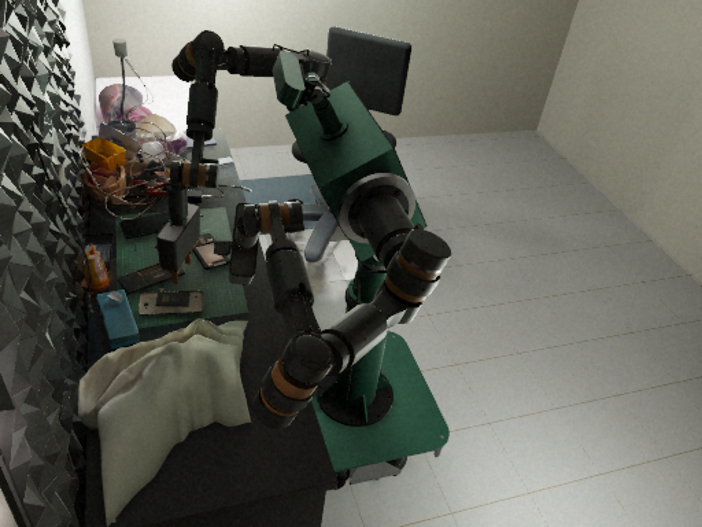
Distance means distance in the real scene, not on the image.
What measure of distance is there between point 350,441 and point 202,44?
1173 millimetres

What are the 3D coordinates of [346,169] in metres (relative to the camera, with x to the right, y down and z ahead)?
(-0.010, -0.190, 1.262)

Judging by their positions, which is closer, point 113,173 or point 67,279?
point 67,279

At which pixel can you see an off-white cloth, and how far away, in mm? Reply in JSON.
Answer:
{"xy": [170, 405], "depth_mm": 1191}

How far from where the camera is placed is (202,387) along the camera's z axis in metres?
1.24

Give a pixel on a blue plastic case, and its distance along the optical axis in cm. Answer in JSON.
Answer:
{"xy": [121, 310], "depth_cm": 141.6}

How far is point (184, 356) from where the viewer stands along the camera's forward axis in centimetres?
124.4

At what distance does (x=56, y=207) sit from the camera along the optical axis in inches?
49.97

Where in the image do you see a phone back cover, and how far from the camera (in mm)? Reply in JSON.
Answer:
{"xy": [151, 299], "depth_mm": 1490}

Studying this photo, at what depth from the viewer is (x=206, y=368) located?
126.1 centimetres

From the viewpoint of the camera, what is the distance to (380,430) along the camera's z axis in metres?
1.91

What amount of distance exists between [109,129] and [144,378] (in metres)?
0.97

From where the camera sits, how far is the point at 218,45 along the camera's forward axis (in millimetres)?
1393

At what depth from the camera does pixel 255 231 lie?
41.32 inches

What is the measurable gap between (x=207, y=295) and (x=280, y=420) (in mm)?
694

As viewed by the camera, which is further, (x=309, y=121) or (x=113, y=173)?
(x=113, y=173)

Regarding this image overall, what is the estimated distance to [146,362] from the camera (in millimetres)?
1239

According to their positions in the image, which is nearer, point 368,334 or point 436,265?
point 368,334

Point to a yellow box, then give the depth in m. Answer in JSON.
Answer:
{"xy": [110, 159], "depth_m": 1.784}

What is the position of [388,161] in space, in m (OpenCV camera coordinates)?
(0.076, -0.207, 1.267)

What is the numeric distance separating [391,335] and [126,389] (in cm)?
117.9
